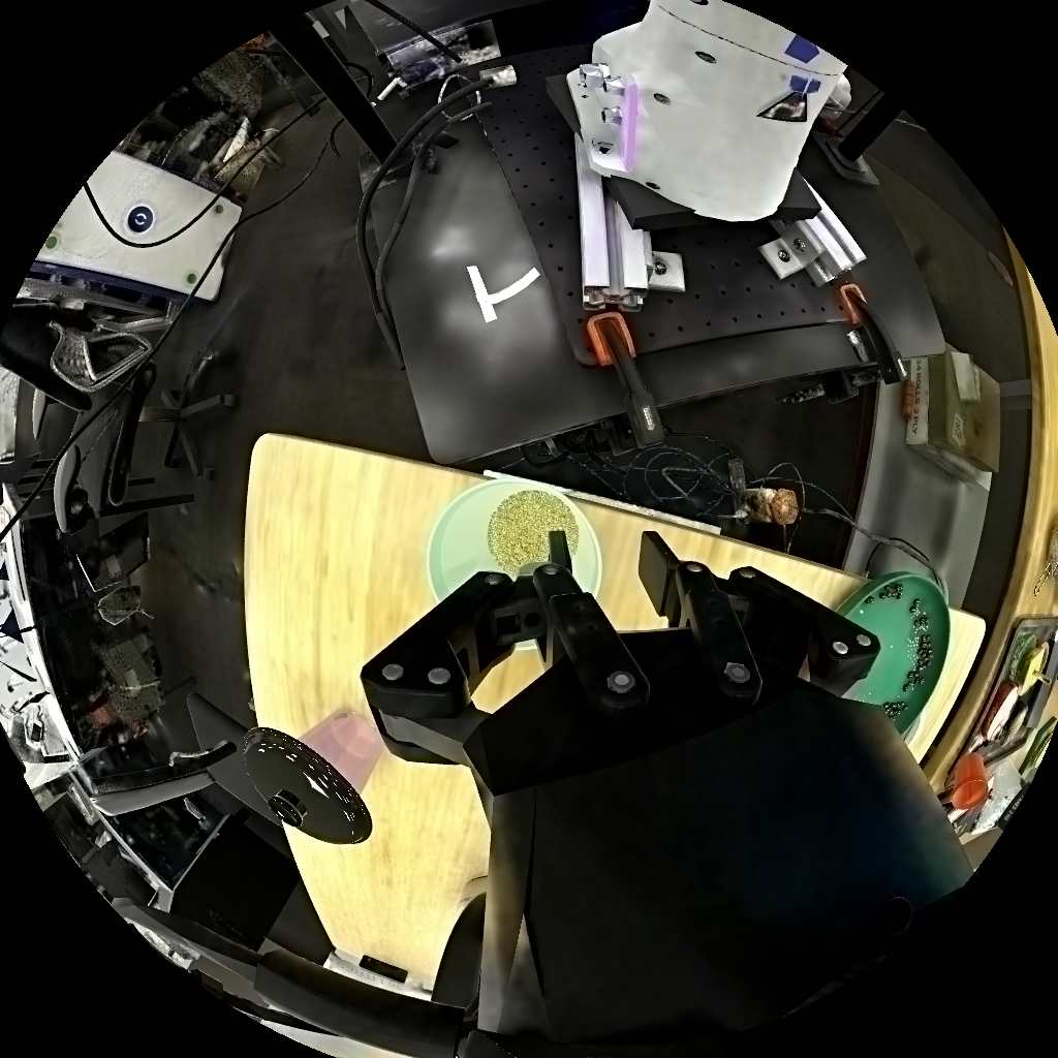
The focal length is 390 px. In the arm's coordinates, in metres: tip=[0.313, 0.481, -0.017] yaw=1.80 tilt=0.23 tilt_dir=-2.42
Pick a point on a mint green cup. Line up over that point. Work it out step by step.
Mint green cup: at (455, 561)
Going straight down, the gripper lands at: (596, 527)
Offset right in the image ≈ -0.072 m
Offset up in the image ≈ -0.010 m
Image right, in the arm's axes = (cos(yaw), sin(yaw)) = (cos(1.80), sin(1.80)) = (-0.227, 0.974)
Image up, in the arm's axes = (-sin(yaw), cos(yaw)) = (-0.974, -0.227)
Move = offset right × image right + offset up × image up = -0.072 × (-0.227, 0.974) + (-0.010) × (-0.974, -0.227) = (0.026, -0.068) m
Target = tip + move = (0.313, 0.481) + (0.026, -0.068) = (0.339, 0.413) m
Length of the move = √(0.026² + (-0.068)²) = 0.073 m
Lined up before moving (within 0.02 m)? 0.073 ≥ 0.02, so no
